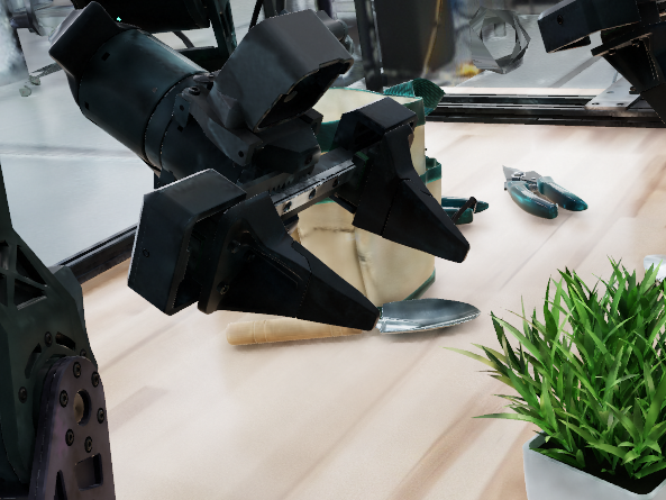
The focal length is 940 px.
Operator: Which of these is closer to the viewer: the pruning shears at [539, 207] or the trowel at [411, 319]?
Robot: the trowel
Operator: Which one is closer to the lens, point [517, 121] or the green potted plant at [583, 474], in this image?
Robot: the green potted plant at [583, 474]
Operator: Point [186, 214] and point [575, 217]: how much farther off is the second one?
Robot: roughly 42.0 centimeters
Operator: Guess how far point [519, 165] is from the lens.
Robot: roughly 98.0 centimeters
